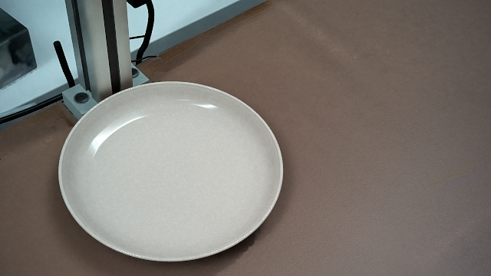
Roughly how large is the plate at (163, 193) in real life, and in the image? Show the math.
Physical size ≈ 19.9 cm
Opposite edges: (58, 171), (283, 171)
Apparent size = 283 − 58 = 225 px
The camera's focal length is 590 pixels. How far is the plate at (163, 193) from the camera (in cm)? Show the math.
Distance from the camera = focal length × physical size ÷ apparent size = 590 × 19.9 ÷ 225 = 52.2 cm
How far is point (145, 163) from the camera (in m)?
0.553
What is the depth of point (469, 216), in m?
0.554
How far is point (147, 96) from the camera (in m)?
0.587
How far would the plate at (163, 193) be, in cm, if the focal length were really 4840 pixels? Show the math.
Distance from the camera = focal length × physical size ÷ apparent size = 4840 × 19.9 ÷ 225 = 428.1 cm
